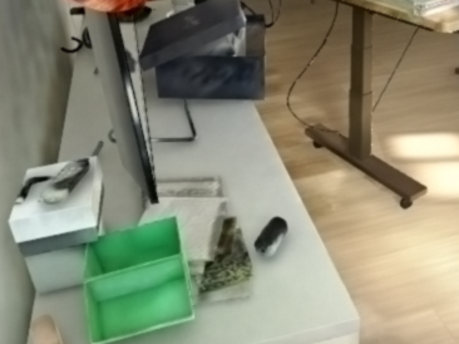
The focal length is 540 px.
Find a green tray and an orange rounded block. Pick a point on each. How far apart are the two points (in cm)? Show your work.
Green tray: at (138, 291), depth ≈ 75.9 cm
Orange rounded block: at (47, 340), depth ≈ 67.8 cm
Difference across the image ≈ 10.3 cm
Depth difference = 75.9 − 67.8 = 8.1 cm
Total distance = √(difference across the image² + depth difference²) = √(10.3² + 8.1²) = 13.1 cm
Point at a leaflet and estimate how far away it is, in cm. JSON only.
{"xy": [220, 268], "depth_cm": 84.5}
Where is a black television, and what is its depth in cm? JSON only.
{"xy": [122, 103], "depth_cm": 87.7}
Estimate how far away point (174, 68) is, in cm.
131.0
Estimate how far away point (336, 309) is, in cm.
76.4
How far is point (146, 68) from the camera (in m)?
1.300
